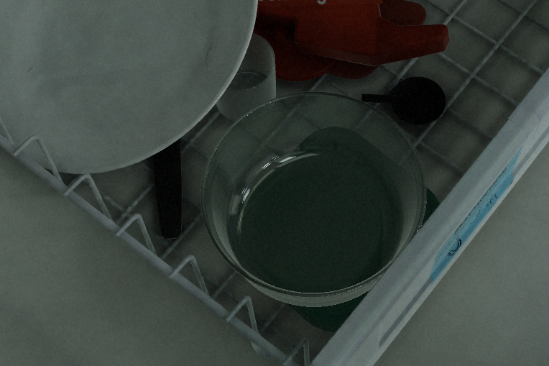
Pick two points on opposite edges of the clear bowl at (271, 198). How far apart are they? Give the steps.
Actual span ≈ 14.9 cm
Edges: (243, 277), (379, 110)
Apparent span = √((379 − 243)² + (277 − 110)²) = 215 px
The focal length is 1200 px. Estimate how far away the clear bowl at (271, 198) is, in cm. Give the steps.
Depth = focal length × actual span / apparent span = 1200 × 14.9 / 215 = 83.2 cm
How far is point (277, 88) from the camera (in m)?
0.918
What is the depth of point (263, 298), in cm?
84.1
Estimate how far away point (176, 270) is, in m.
0.745
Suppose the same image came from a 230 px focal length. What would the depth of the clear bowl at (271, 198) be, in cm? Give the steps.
Depth = focal length × actual span / apparent span = 230 × 14.9 / 215 = 15.9 cm
